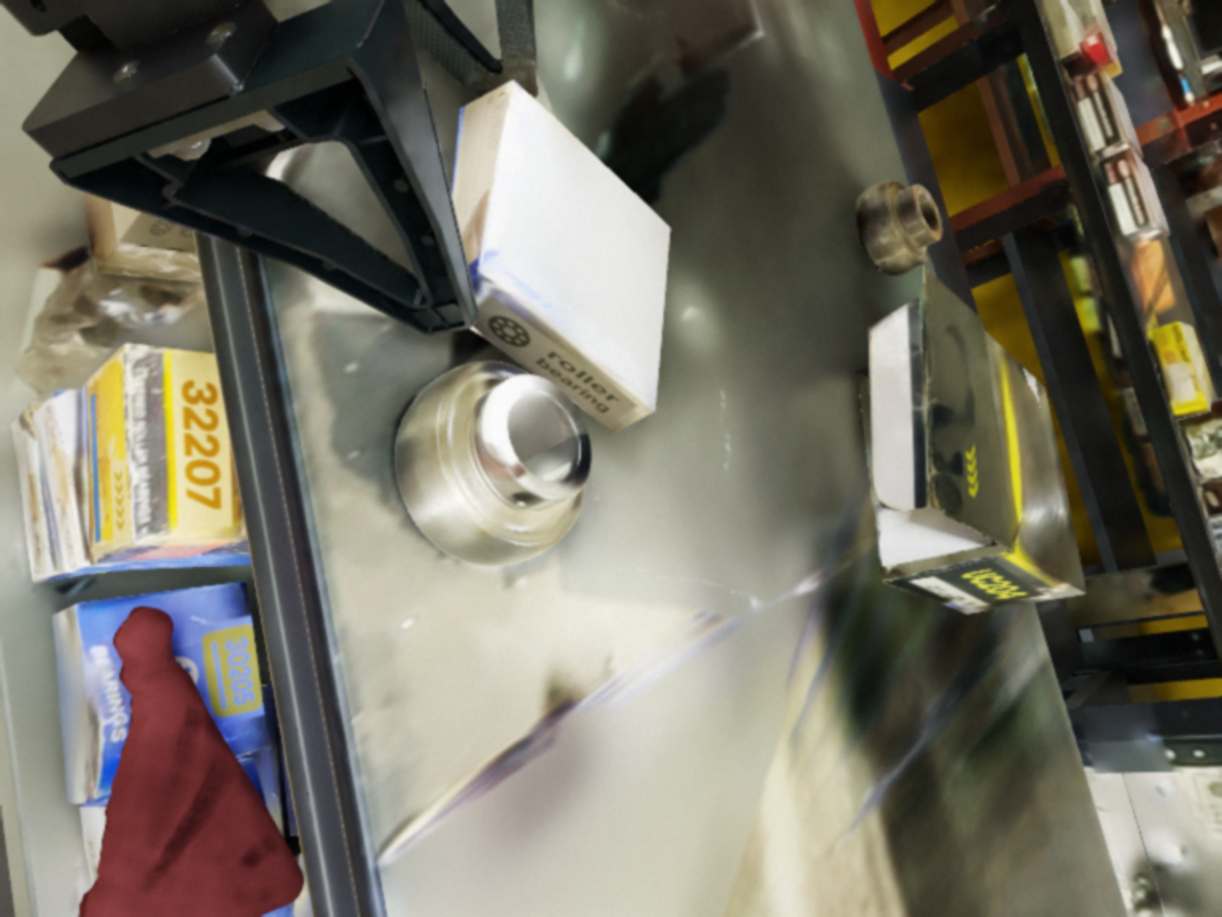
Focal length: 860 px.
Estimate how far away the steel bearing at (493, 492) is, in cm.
20.1
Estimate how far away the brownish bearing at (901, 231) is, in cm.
41.6
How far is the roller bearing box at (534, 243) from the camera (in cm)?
23.8
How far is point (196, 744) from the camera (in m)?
0.34
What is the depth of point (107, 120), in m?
0.14
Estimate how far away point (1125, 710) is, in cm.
91.4
